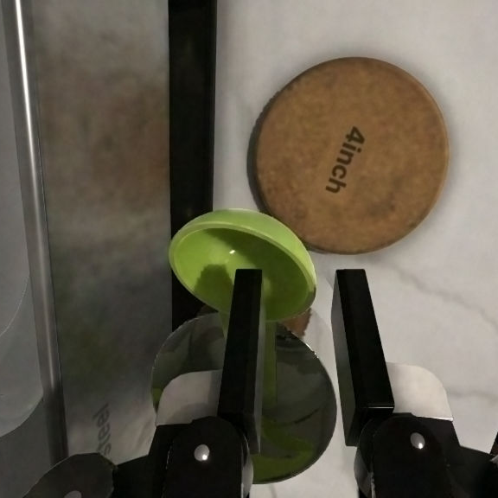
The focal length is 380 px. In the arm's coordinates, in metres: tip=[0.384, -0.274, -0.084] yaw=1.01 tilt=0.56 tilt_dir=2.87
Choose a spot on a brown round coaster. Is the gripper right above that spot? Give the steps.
Brown round coaster: pixel (359, 129)
Going straight down, the gripper lands at: (303, 283)
Error right in the image ≈ 0.013 m
Error up in the image ≈ 0.051 m
Image right, in the arm's axes = (cos(yaw), sin(yaw)) = (cos(1.01), sin(1.01)) = (0.532, 0.847)
Image up, in the arm's axes = (-sin(yaw), cos(yaw)) = (-0.847, 0.532)
Move = error right * image right + error up * image up = 0.013 * (0.532, 0.847) + 0.051 * (-0.847, 0.532) = (-0.036, 0.038) m
Target = tip + move = (0.384, -0.274) + (-0.036, 0.038) = (0.348, -0.236) m
Distance to move = sqrt((-0.036)^2 + 0.038^2) = 0.052 m
Lined up (within 0.02 m)? 0.052 >= 0.02, so no
